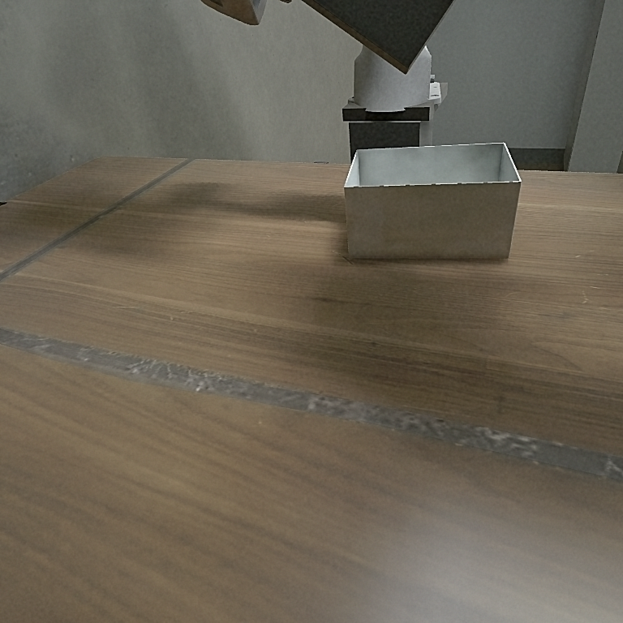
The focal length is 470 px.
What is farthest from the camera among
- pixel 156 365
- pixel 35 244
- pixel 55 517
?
pixel 35 244

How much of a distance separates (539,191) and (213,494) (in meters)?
0.51

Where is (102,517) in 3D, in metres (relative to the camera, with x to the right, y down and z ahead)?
(-0.124, 0.122, 0.276)

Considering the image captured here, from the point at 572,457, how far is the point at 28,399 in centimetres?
38.6

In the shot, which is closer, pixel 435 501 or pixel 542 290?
pixel 435 501

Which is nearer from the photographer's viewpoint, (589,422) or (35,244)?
(589,422)

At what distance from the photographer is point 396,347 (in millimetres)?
369

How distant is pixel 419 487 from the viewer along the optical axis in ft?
0.89

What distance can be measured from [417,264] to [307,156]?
1.39 m

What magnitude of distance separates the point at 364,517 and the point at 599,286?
29.6 cm

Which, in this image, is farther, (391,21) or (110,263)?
(110,263)

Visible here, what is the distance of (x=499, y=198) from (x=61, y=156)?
76.9 cm

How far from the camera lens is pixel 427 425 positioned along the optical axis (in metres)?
0.30

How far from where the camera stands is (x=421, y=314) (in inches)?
15.75

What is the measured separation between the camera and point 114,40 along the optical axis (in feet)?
2.98

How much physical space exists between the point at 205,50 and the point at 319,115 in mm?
711

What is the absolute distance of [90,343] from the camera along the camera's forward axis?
0.42 m

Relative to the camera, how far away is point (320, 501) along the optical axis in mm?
269

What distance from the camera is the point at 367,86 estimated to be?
88.6cm

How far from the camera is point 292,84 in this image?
1.57 metres

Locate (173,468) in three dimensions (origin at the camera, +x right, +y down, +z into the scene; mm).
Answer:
(-88, 100, 299)

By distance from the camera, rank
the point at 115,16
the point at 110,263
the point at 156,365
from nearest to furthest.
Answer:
the point at 156,365 → the point at 110,263 → the point at 115,16

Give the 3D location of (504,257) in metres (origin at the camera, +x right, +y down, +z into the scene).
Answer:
(0.188, -0.053, 0.455)
